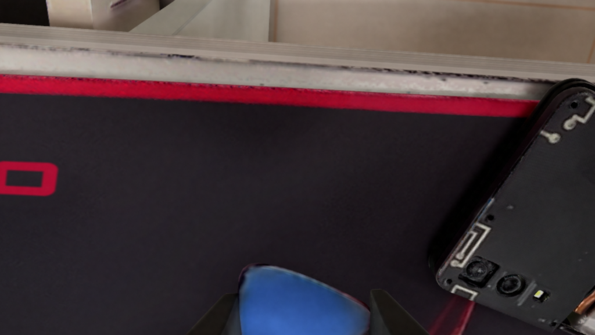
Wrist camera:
Less than 70 mm from the camera: is that where the black phone located at (506,153) is?
nope
depth of the surface at (451,153)
151 mm
Need depth of the surface at (145,118) from the camera.
147 mm
How far away does the surface at (515,280) sit from the point where this was shot?
161 mm
Which is farther out, the surface at (130,196) or the surface at (410,316)?
the surface at (130,196)
Could you tell me how far apart the black phone located at (506,153) and the surface at (451,153) really are?
15 mm
